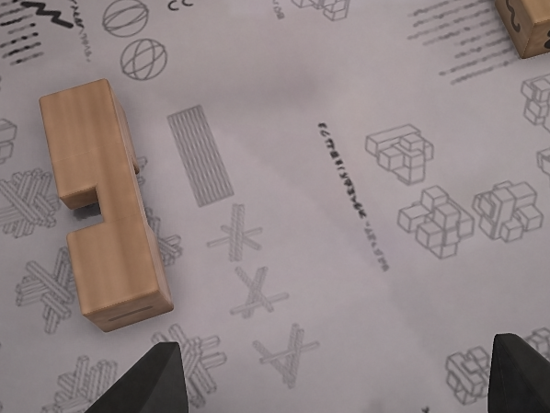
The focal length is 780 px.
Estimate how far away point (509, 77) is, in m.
0.22
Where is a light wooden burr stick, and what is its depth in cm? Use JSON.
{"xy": [85, 116], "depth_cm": 20.1}
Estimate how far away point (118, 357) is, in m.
0.19
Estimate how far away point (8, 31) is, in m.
0.24
